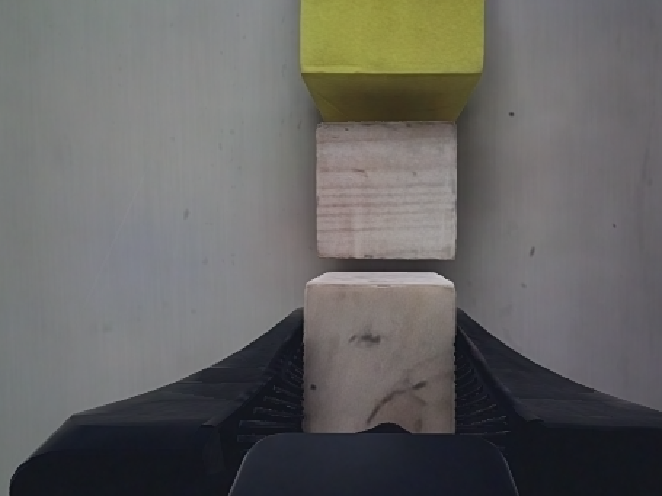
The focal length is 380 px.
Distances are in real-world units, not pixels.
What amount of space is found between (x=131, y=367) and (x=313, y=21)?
18.0cm

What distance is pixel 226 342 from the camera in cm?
19.5

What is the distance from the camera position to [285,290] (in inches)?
7.49

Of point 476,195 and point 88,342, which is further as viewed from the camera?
point 88,342

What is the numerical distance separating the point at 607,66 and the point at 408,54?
0.391 feet

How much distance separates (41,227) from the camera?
0.209 m

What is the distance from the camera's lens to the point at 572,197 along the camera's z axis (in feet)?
0.553

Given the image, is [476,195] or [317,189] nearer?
[317,189]

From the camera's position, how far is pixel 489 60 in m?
0.175

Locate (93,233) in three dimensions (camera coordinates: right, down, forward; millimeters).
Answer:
(-115, -7, 205)

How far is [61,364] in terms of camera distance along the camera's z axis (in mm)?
208

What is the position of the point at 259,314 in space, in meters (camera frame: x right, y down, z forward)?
(-0.033, 0.034, 0.192)

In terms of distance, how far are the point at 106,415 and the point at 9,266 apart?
20.0cm

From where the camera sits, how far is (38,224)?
20.9 centimetres

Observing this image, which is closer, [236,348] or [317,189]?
[317,189]

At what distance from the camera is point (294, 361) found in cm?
9.1

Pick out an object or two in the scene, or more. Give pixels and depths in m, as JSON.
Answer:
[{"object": "striped grain wooden cube", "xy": [396, 214], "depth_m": 0.132}]

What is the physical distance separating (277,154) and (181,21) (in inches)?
3.16
